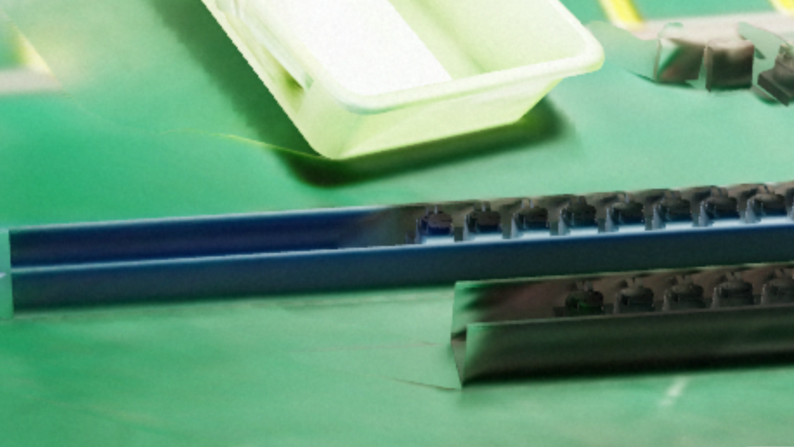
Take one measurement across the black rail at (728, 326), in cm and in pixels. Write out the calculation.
Physical size ≈ 8.9 cm
Opposite edges: (724, 265), (731, 372)
Apparent size = sqrt((731 - 724)^2 + (372 - 265)^2) = 107 px
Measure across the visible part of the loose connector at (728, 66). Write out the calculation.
Physical size ≈ 5.0 cm
Opposite edges: (728, 40), (728, 91)
Apparent size = 91 - 40 = 51 px
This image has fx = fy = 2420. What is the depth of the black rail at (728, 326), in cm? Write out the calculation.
Distance = focal length * physical size / apparent size = 2420 * 8.9 / 107 = 201.3 cm
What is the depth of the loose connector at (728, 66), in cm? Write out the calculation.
Distance = focal length * physical size / apparent size = 2420 * 5.0 / 51 = 237.3 cm
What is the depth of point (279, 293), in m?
2.056
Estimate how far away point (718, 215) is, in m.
2.093
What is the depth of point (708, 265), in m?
2.104
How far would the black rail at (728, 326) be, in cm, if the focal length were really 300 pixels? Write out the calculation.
Distance = focal length * physical size / apparent size = 300 * 8.9 / 107 = 25.0 cm
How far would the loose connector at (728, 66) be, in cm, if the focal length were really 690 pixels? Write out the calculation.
Distance = focal length * physical size / apparent size = 690 * 5.0 / 51 = 67.6 cm
